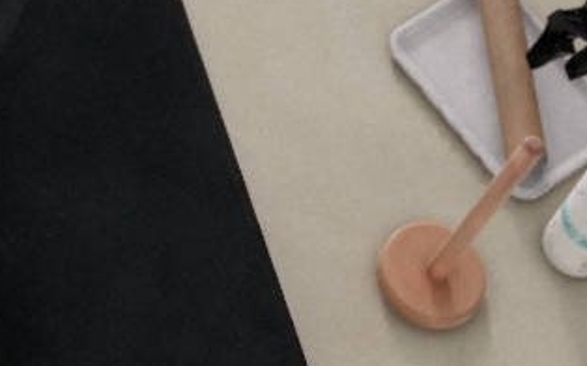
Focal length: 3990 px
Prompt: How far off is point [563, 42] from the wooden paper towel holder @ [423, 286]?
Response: The distance from the wooden paper towel holder @ [423, 286] to point [563, 42] is 0.3 metres.

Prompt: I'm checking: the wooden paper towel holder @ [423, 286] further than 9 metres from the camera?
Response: No

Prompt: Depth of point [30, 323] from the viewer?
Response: The camera is separated from point [30, 323] by 5.3 metres.

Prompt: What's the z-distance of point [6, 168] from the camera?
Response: The picture puts point [6, 168] at a depth of 5.4 metres.

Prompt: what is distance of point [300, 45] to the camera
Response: Measured from the camera, point [300, 45] is 4.7 metres away.

